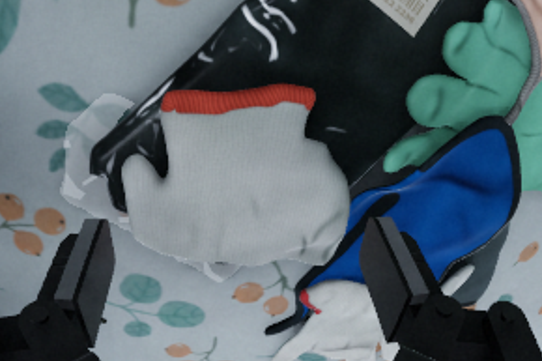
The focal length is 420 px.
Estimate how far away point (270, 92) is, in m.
0.182
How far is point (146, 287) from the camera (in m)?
0.267
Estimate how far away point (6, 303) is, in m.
0.278
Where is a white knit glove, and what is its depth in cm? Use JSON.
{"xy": [255, 161], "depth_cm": 19.6}
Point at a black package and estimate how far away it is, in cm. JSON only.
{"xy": [341, 42], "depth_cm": 18.1}
